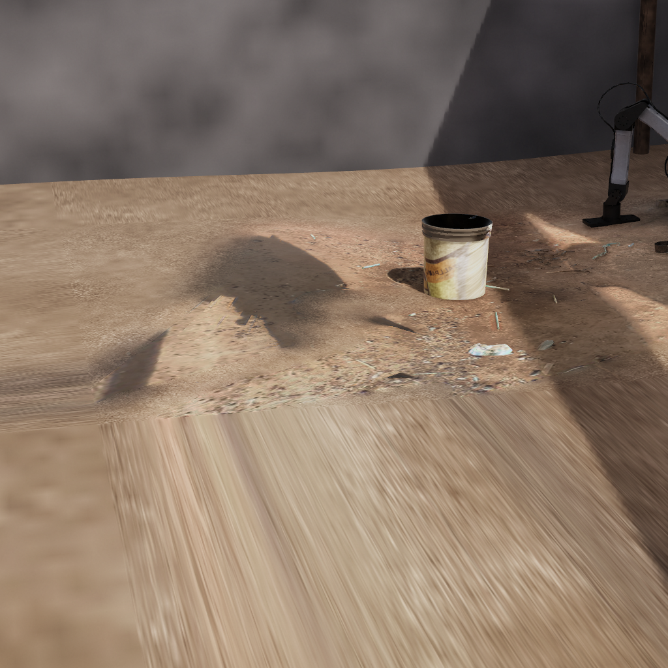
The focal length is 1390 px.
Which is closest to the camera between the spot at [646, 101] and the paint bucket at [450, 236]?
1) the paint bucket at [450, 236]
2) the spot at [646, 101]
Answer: 1) the paint bucket at [450, 236]
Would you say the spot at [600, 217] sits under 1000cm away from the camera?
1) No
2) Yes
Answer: 2) Yes
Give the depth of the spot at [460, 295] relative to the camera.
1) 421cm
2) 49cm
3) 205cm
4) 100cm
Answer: 1) 421cm
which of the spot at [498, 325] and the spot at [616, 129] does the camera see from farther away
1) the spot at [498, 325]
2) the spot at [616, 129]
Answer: 2) the spot at [616, 129]
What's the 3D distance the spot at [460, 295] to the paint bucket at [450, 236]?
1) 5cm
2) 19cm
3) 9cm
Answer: 2) 19cm
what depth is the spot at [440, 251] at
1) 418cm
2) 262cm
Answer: 1) 418cm
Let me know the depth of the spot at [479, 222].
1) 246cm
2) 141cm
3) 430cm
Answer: 3) 430cm
